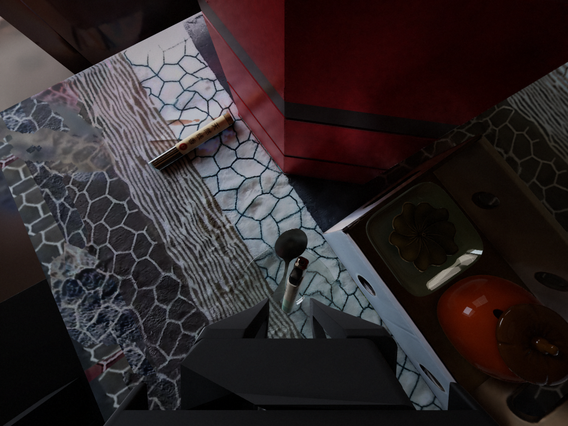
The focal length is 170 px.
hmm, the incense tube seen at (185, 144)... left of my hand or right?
Looks like left.

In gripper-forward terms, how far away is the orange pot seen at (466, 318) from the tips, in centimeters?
I'd say 2.5 cm.

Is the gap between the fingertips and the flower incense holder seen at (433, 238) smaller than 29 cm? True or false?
true

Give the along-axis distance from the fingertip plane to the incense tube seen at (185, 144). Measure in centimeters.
About 9.3 cm, forward only.

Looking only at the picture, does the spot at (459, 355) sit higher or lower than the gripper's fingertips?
In the picture, the spot at (459, 355) appears lower than the gripper's fingertips.

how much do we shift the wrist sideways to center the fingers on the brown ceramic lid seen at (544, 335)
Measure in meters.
Something like 0.223 m right.

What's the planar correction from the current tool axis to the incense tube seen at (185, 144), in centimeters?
It's 13.1 cm left and 15.8 cm up in the gripper's frame.

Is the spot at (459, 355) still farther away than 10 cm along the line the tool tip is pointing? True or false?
false

